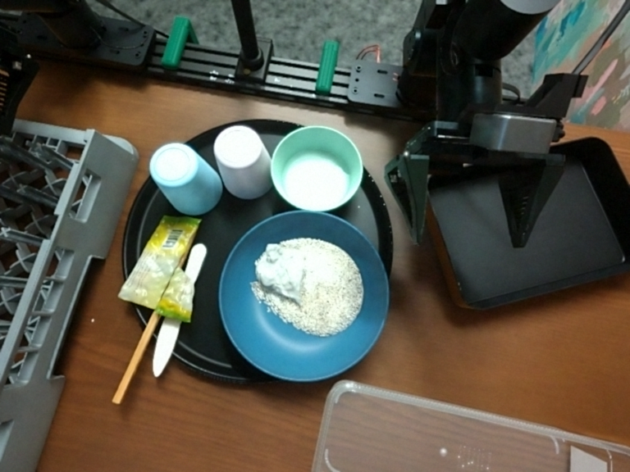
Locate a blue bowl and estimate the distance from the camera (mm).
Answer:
(293,358), 436 mm

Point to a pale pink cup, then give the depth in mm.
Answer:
[250,157], 420 mm

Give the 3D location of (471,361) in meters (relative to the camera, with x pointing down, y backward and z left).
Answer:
(0.164, -0.459, -0.203)

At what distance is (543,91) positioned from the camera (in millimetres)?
253

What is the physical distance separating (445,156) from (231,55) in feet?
1.275

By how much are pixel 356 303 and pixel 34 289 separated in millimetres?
360

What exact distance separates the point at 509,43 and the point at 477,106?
6.2 cm

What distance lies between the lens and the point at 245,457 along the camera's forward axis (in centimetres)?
43.0

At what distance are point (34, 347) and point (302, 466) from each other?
337mm

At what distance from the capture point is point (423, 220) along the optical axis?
309 mm

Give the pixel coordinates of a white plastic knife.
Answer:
[166, 335]

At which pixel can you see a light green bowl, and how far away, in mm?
(323, 177), 506 mm

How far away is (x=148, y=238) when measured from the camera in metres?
0.485

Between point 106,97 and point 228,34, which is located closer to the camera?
point 106,97

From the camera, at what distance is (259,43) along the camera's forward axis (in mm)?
527

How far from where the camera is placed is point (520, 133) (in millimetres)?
236

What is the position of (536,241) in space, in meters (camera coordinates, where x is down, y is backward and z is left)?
(0.007, -0.495, -0.310)

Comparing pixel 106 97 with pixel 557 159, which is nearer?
pixel 557 159

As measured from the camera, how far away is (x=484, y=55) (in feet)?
0.953

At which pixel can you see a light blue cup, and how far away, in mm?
(173,178), 412 mm

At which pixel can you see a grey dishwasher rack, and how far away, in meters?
(39, 324), 0.400 meters

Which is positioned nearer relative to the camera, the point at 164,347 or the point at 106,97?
the point at 164,347

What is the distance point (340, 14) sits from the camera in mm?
1494
